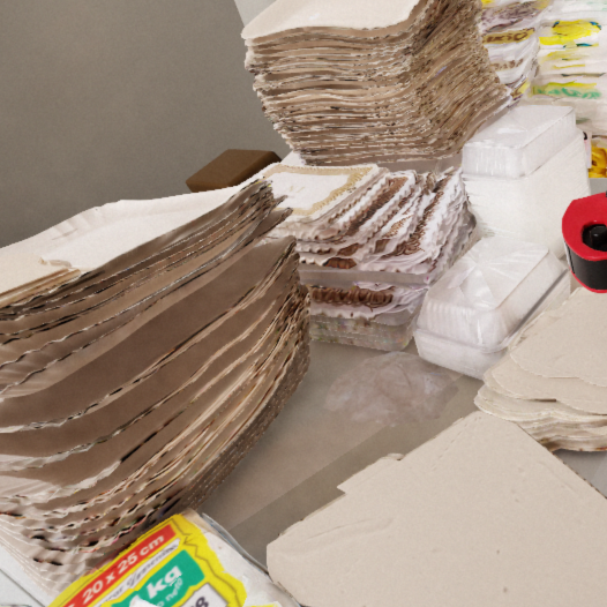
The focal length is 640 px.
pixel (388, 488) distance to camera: 20 inches
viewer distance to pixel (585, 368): 23 inches
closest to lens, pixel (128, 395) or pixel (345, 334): Pixel (128, 395)
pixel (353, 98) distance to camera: 33 inches
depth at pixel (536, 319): 27 inches
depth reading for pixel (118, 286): 20 inches
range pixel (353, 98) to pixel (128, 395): 19 inches
